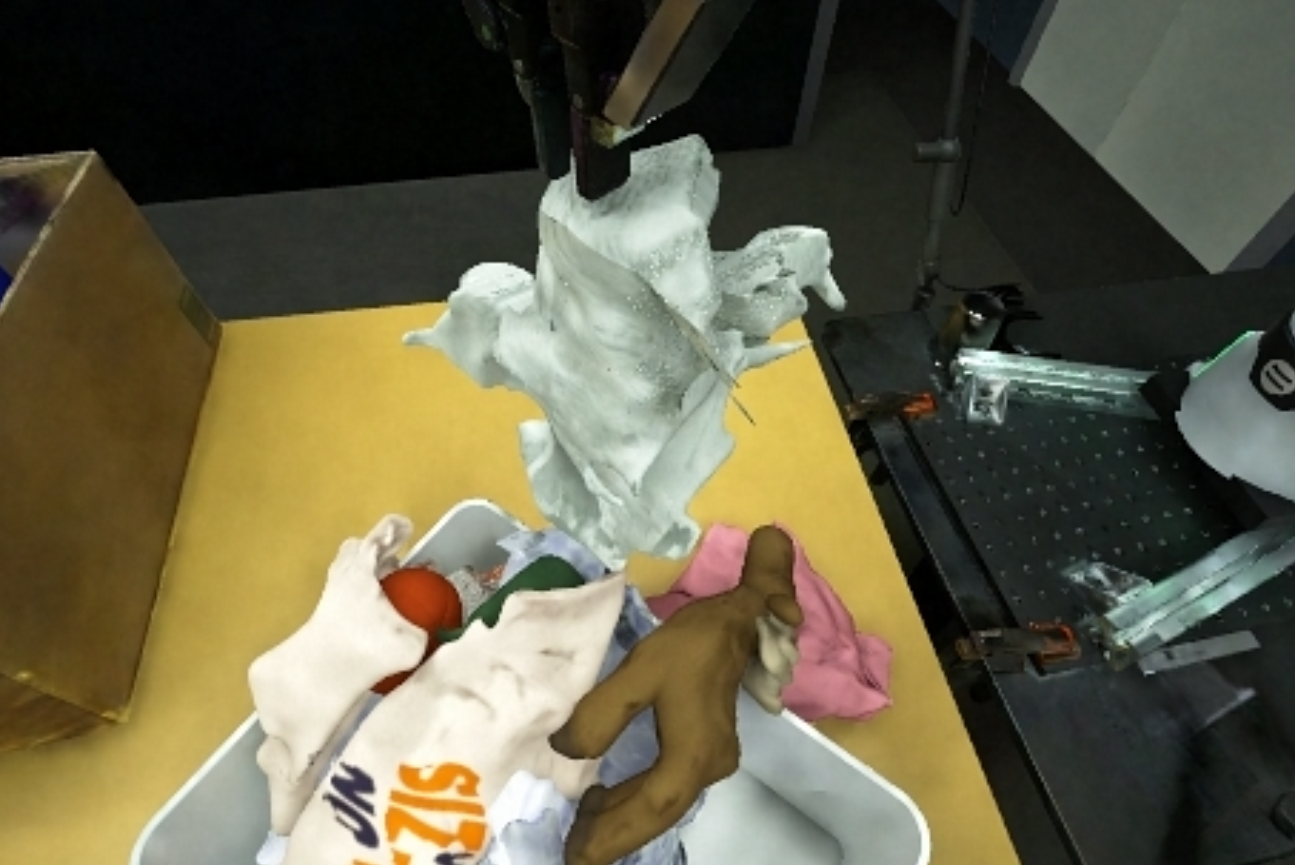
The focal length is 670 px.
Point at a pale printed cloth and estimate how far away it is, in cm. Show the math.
Pixel: (409, 795)
Edges: (262, 729), (598, 773)
Size in pixels = √((598 − 262)² + (773 − 729)²) = 339 px
Real size ≈ 21.2 cm
Distance from the camera = focal length × real size ÷ size in pixels = 670 × 21.2 ÷ 339 = 41.9 cm
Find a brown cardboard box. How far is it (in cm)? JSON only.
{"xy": [4, 655], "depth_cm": 46.4}
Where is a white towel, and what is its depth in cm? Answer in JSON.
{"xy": [640, 435], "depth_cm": 31.8}
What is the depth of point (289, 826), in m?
0.438
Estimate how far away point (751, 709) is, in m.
0.457
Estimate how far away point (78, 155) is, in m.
0.656
